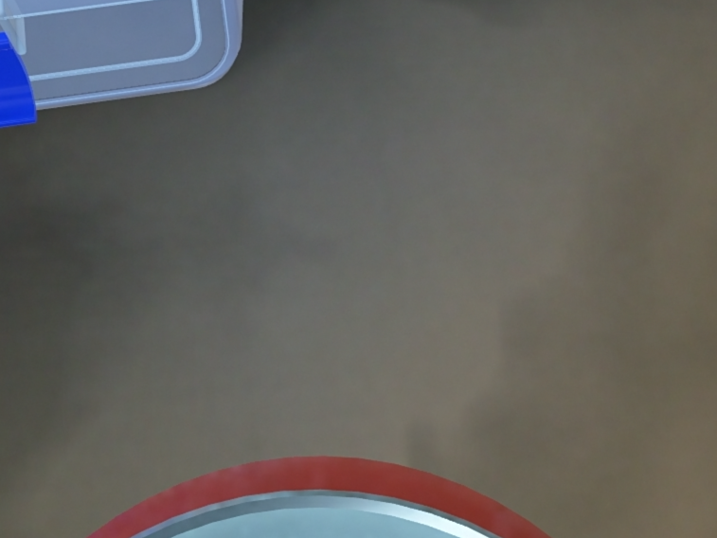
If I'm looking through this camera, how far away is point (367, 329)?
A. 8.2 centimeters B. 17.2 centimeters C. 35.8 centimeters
C. 35.8 centimeters

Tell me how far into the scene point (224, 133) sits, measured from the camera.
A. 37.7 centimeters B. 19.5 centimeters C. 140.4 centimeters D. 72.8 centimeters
A. 37.7 centimeters

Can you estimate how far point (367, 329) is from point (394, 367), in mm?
15 millimeters.

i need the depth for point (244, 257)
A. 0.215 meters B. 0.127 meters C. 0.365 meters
C. 0.365 meters

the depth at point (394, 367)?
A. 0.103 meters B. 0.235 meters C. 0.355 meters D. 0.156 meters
C. 0.355 meters

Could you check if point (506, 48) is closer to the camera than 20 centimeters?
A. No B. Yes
A. No

